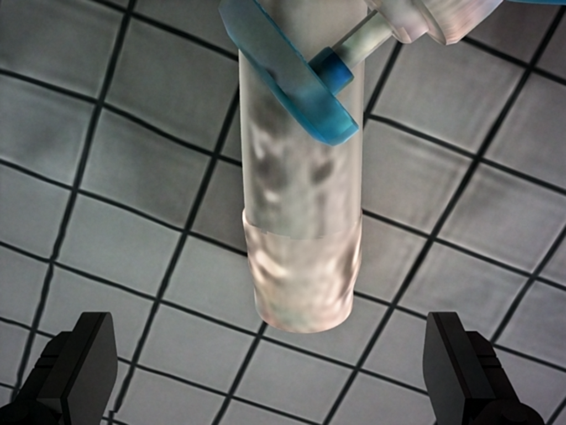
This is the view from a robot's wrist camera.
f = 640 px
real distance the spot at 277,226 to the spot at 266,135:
3.2 cm
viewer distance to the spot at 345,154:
21.0 cm
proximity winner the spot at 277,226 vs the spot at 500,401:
the spot at 500,401
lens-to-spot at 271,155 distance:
20.7 cm
